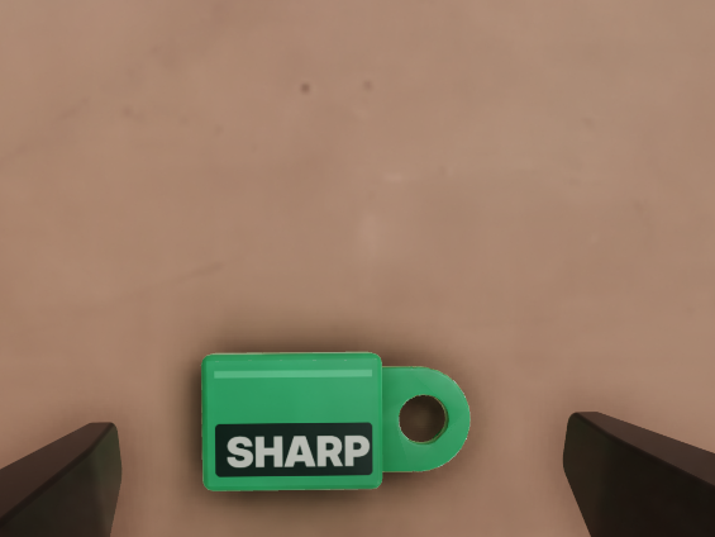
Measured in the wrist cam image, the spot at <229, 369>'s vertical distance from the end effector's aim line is 0.007 metres up.
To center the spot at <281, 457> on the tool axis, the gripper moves 0.010 metres left and 0.008 metres down.
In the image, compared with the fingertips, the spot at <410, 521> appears lower.
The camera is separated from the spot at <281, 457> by 0.128 metres.
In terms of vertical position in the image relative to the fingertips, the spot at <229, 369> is further up.
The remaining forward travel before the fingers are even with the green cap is 0.014 metres.
